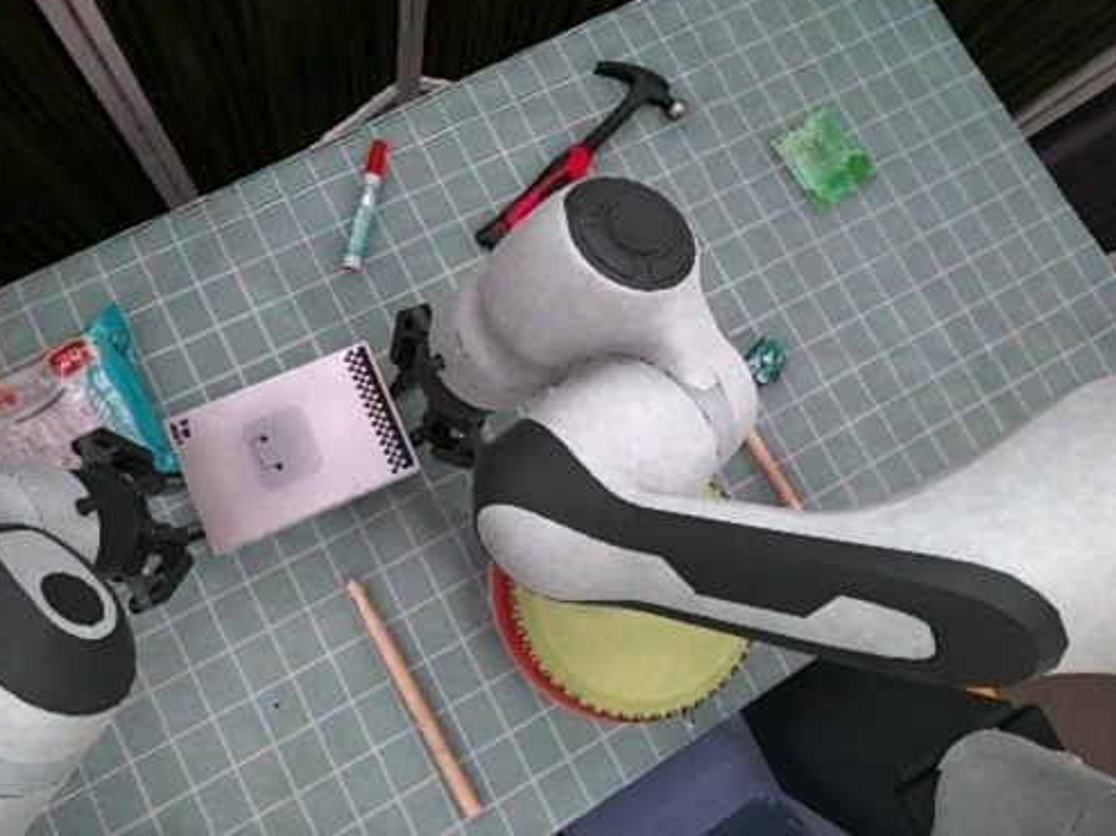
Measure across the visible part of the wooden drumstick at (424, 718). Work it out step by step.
True size ≈ 23.3 cm
Opposite edges: (351, 579), (475, 815)
Size in pixels = sqrt((475 - 351)^2 + (815 - 579)^2) = 267 px
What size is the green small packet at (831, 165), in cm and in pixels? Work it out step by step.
True size ≈ 9.4 cm
Opposite edges: (798, 122), (849, 189)
Size in pixels = sqrt((849 - 798)^2 + (189 - 122)^2) = 84 px
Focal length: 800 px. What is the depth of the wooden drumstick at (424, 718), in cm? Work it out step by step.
Distance from the camera = focal length * true size / size in pixels = 800 * 23.3 / 267 = 69.8 cm
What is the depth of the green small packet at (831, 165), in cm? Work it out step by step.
Distance from the camera = focal length * true size / size in pixels = 800 * 9.4 / 84 = 89.5 cm
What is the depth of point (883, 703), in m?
0.913
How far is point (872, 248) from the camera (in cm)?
87.5
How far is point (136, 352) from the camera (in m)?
0.765
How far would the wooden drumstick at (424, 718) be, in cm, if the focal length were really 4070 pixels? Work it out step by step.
Distance from the camera = focal length * true size / size in pixels = 4070 * 23.3 / 267 = 355.2 cm
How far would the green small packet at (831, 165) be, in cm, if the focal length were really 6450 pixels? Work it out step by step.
Distance from the camera = focal length * true size / size in pixels = 6450 * 9.4 / 84 = 721.8 cm
